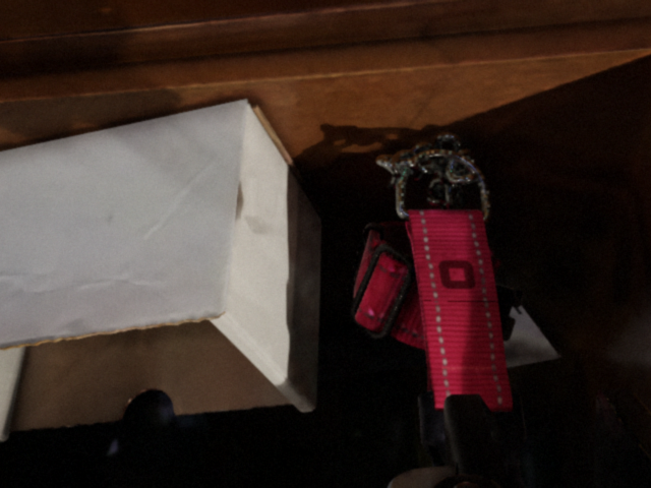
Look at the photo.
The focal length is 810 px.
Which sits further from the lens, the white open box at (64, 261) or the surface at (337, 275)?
The surface at (337, 275).
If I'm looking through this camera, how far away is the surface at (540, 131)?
29.0 centimetres.
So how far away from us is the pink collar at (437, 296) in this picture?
24.8 centimetres.
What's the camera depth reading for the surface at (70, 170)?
28.6 centimetres.
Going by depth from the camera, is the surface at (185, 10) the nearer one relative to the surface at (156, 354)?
Yes.
